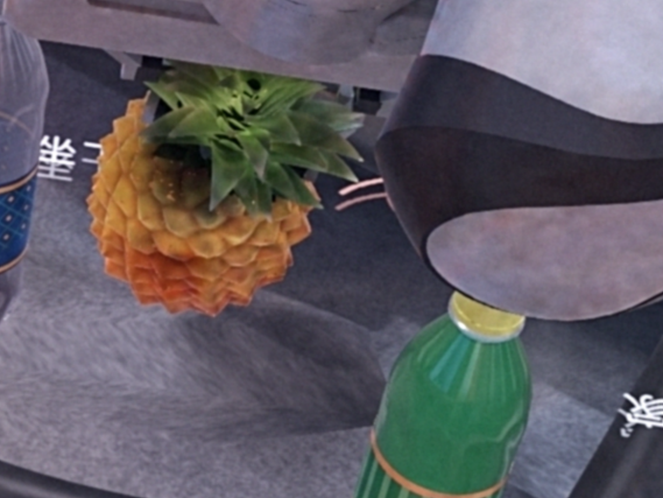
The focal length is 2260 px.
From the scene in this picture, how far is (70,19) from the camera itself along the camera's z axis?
0.805m

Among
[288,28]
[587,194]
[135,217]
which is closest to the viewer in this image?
[587,194]

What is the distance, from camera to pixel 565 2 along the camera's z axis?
0.626m

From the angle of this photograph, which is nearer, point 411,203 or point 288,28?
point 411,203

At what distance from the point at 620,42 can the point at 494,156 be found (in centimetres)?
4.7

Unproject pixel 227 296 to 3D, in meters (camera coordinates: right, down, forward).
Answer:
(-0.047, 0.022, 1.025)

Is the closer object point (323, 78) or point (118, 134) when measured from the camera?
point (323, 78)

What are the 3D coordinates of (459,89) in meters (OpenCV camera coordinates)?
(0.035, -0.044, 0.625)

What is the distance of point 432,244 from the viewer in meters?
0.644

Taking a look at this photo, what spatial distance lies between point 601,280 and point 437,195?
0.170 feet

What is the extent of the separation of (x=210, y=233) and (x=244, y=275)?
38 mm

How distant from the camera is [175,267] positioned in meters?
0.975

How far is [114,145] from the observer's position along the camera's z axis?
985mm

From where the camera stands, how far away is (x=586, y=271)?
2.058 ft

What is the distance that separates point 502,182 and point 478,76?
0.031 m

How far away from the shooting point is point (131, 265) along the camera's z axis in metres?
1.001

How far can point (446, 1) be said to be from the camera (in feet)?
2.155
